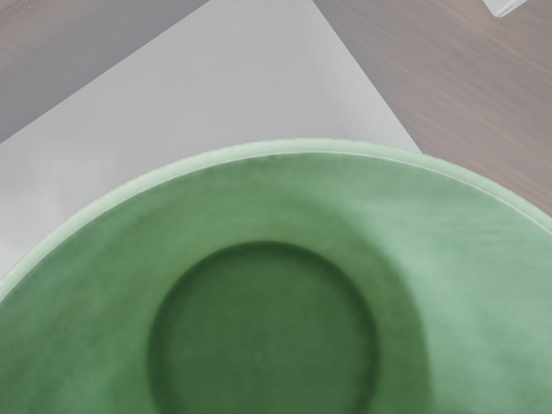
estimated depth of pixel (60, 397) (inches): 3
distance from pixel (330, 326) to pixel (215, 200) (inches): 3
depth to pixel (166, 307) (inches): 5
3D dist pixel (166, 307) to pixel (60, 397) (inches): 2
